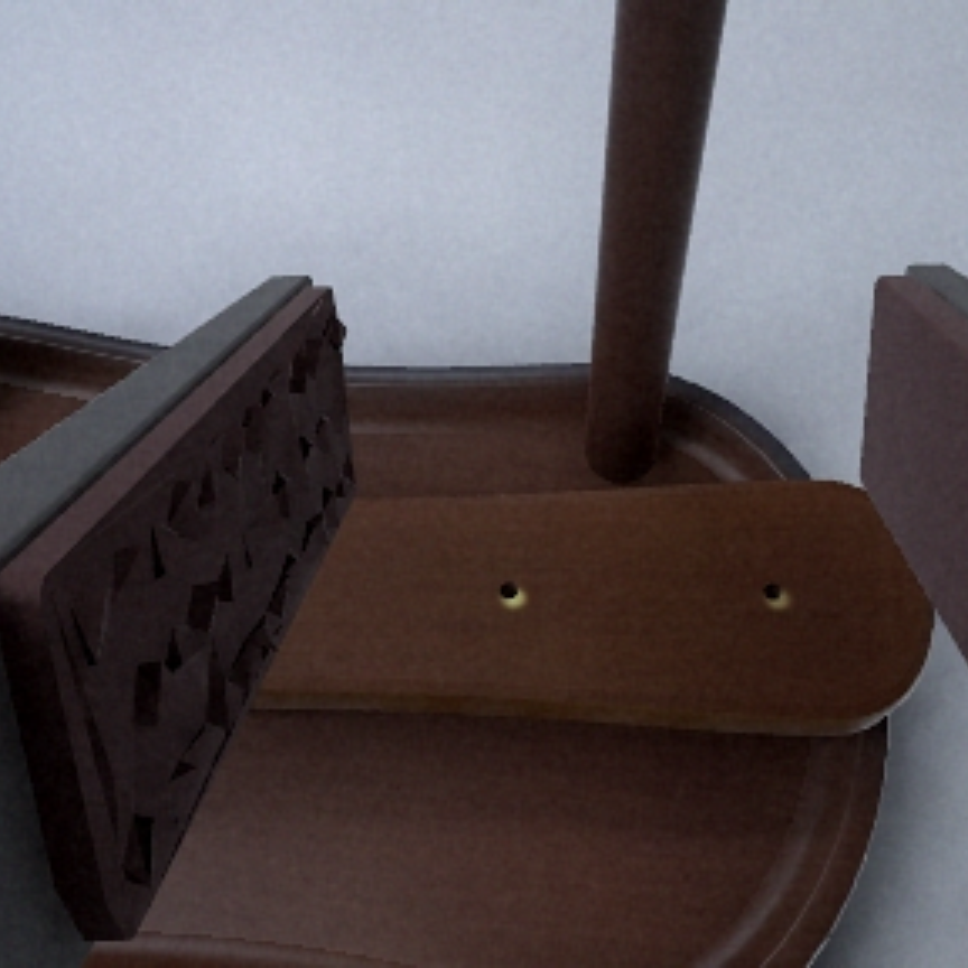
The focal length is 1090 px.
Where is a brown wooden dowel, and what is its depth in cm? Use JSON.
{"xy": [670, 85], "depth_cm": 14.8}
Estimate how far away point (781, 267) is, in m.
0.263
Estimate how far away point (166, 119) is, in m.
0.271
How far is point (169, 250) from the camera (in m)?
0.255
